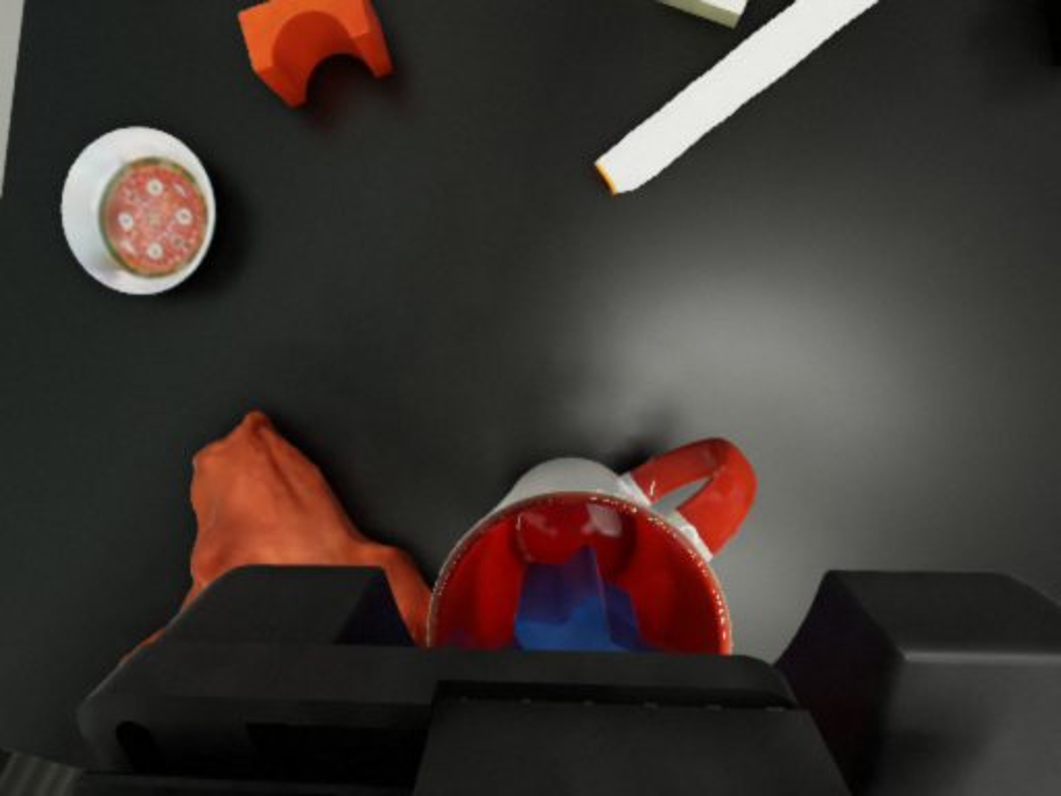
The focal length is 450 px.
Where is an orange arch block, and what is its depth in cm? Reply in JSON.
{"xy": [289, 54], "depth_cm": 22.5}
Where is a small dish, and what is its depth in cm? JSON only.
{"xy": [133, 245], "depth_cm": 25.0}
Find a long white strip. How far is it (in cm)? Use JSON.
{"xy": [703, 108], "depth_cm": 22.4}
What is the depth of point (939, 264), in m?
0.223
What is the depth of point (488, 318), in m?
0.241
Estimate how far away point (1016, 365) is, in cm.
22.2
